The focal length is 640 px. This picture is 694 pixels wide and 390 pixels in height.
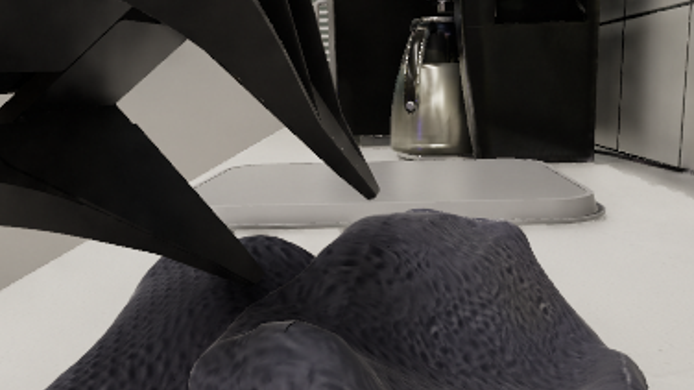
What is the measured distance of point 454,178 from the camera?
2.181ft

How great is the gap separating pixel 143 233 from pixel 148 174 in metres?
0.029

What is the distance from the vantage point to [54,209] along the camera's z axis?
0.170 metres

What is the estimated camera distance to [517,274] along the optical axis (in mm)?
234

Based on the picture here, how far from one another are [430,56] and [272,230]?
1.563 ft

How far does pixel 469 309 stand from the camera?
21.3 centimetres

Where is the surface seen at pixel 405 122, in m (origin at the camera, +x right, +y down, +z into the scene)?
(0.087, -0.105, 0.942)

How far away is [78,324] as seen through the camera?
34.4 centimetres

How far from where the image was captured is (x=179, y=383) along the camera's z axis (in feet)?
0.623

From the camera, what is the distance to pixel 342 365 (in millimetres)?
139

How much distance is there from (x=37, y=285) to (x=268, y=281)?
10.20 inches

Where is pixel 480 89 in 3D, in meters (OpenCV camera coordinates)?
(0.184, -0.143, 0.873)

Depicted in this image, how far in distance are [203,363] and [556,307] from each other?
13.5cm

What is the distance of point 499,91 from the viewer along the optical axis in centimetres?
87.1
